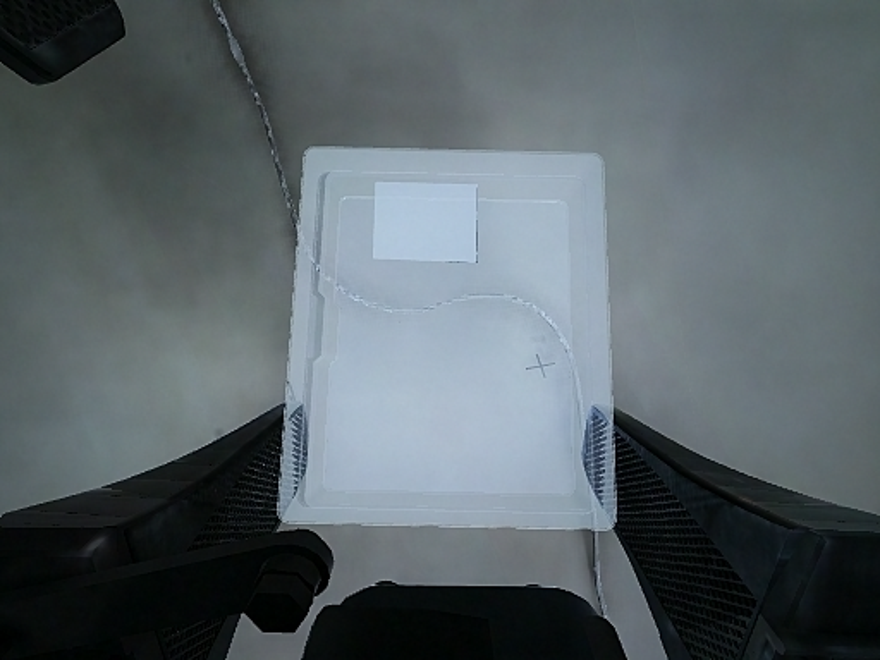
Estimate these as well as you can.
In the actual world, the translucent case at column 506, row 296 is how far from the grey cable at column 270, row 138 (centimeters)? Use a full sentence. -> The straight-line distance between the translucent case at column 506, row 296 and the grey cable at column 270, row 138 is 13.7 cm.
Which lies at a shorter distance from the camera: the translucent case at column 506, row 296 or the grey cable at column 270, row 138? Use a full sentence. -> For the translucent case at column 506, row 296 versus the grey cable at column 270, row 138, closer to the camera is the translucent case.
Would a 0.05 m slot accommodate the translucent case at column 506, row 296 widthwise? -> No
